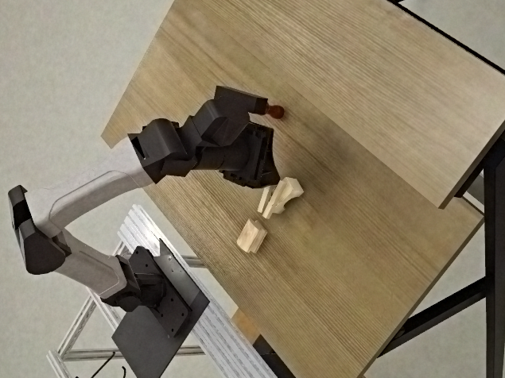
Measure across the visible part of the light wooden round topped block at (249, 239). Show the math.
Actual size: about 5.8 cm
Edge pixels: (244, 250), (259, 222)
Size in pixels = sqrt((259 - 244)^2 + (250 - 222)^2) = 32 px
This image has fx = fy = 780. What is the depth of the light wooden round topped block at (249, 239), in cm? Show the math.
Depth = focal length * actual size / size in pixels = 780 * 5.8 / 32 = 141.4 cm
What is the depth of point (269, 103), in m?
1.384
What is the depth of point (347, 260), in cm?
122.8
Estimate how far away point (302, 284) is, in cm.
128.6
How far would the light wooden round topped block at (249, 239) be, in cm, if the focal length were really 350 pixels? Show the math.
Depth = focal length * actual size / size in pixels = 350 * 5.8 / 32 = 63.4 cm
